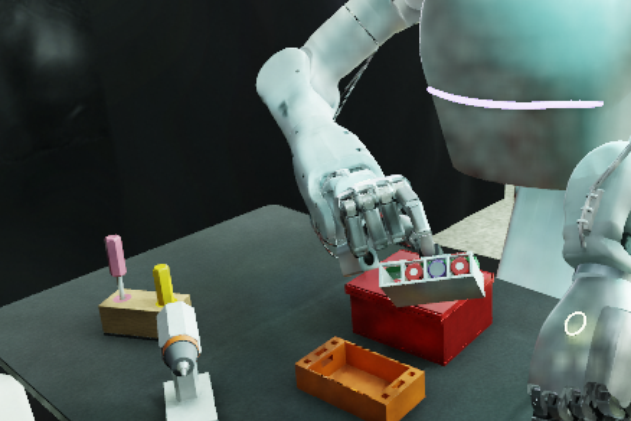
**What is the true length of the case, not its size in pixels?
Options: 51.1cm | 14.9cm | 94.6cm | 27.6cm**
14.9cm

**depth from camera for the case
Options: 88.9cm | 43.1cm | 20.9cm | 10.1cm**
88.9cm

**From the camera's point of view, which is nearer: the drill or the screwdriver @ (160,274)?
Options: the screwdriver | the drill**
the drill

